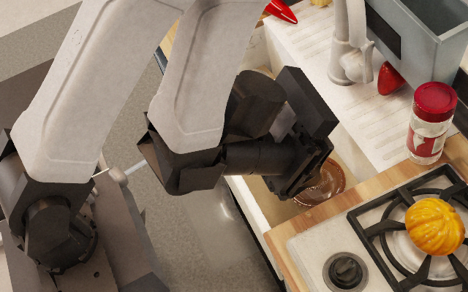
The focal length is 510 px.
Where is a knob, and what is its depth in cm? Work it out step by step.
Pixel: (346, 268)
Edges: (328, 273), (362, 273)
Size in the image = 362 - 328 = 34 px
Physical size: about 3.6 cm
Depth = focal length * physical size / size in the image = 510 * 3.6 / 34 = 54.0 cm
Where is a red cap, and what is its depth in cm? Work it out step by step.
Pixel: (434, 104)
Edges: (413, 96), (455, 107)
Size in the image = sqrt((455 - 413)^2 + (107 - 96)^2) = 43 px
Physical size: about 4.3 cm
Depth = focal length * physical size / size in the image = 510 * 4.3 / 43 = 51.0 cm
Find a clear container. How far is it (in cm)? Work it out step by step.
Pixel: (431, 136)
Edges: (407, 134), (444, 141)
Size in the image = sqrt((444 - 407)^2 + (141 - 134)^2) = 38 px
Physical size: about 4.1 cm
Depth = focal length * physical size / size in the image = 510 * 4.1 / 38 = 55.0 cm
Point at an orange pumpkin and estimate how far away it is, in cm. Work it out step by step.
Pixel: (433, 233)
Edges: (416, 202), (453, 251)
Size in the image = sqrt((453 - 416)^2 + (251 - 202)^2) = 61 px
Physical size: about 6.0 cm
Depth = focal length * physical size / size in the image = 510 * 6.0 / 61 = 50.2 cm
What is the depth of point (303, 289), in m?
0.571
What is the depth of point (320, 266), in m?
0.569
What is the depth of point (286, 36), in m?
0.779
